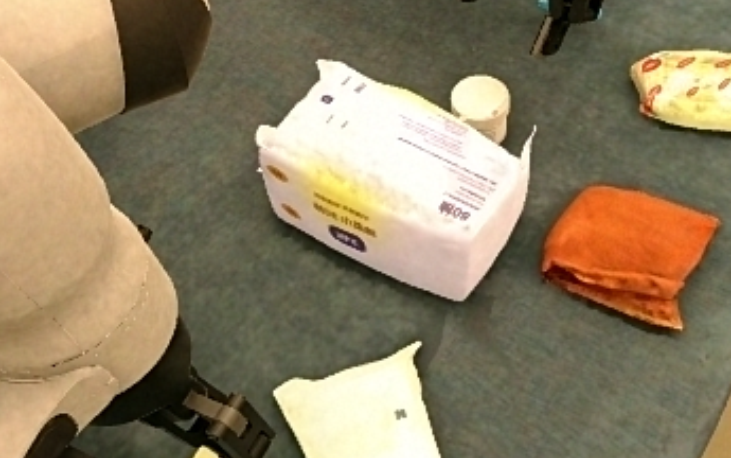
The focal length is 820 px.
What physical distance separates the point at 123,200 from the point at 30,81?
16.50 inches

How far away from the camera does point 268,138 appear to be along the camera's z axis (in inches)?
26.51

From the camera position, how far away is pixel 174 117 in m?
0.830

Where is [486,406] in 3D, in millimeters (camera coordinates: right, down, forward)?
(95, 138, 628)

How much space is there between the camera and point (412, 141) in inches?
25.53

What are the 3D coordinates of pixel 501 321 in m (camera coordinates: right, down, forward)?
(0.113, 0.076, 0.664)

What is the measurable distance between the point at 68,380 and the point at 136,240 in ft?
0.218

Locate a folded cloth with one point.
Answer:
(600, 255)

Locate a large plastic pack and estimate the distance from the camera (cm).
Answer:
(424, 189), 62.3 cm

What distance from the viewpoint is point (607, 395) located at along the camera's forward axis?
2.023 feet

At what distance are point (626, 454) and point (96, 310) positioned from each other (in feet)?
1.315

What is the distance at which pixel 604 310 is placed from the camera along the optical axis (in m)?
0.655

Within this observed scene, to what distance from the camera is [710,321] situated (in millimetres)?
635

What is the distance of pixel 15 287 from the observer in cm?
32.6

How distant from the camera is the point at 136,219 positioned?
2.528 ft
